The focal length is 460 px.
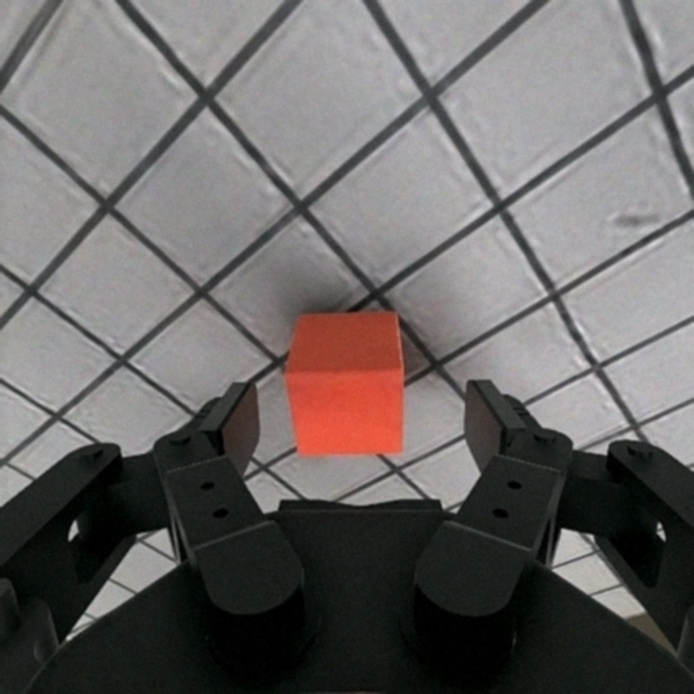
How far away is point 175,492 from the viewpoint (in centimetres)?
8.0

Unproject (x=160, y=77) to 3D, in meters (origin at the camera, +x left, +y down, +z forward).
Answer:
(0.050, -0.072, 0.122)

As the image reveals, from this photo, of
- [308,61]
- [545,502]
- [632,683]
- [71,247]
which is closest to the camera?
[632,683]

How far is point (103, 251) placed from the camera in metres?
0.151

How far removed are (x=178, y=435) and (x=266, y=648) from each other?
6.3cm

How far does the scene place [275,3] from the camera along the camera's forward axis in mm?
112

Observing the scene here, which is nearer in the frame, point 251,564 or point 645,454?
point 251,564

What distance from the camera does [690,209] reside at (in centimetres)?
13.7

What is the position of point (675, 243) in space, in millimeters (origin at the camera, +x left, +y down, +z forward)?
(-103, -33, 143)

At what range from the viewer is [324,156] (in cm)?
13.2

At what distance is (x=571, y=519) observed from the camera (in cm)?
10.3

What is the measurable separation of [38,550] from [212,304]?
0.316 feet

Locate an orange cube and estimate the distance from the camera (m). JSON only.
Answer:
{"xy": [338, 411], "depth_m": 0.141}

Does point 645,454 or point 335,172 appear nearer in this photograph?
point 645,454

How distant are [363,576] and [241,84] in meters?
0.122

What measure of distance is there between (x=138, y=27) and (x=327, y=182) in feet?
0.198

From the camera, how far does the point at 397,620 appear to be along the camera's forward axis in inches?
2.41

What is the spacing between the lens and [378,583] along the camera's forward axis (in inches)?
2.65
